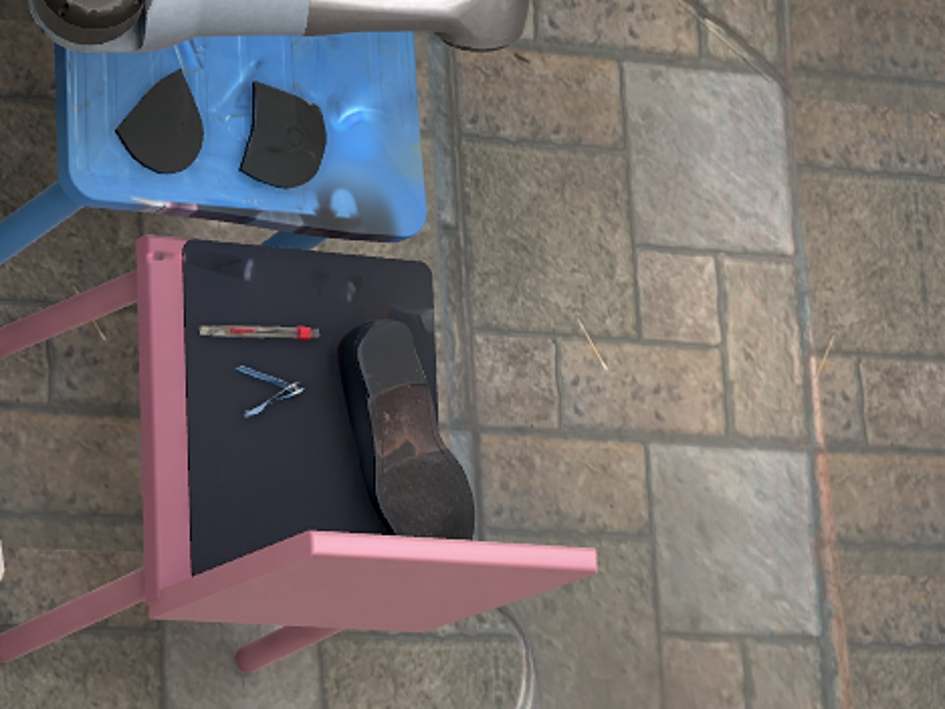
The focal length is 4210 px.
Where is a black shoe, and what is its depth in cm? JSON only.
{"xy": [410, 493], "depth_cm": 432.7}
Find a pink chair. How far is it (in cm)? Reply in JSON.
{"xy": [297, 564], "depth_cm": 398.2}
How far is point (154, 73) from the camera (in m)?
4.294
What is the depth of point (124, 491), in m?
4.707
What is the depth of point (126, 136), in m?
4.255
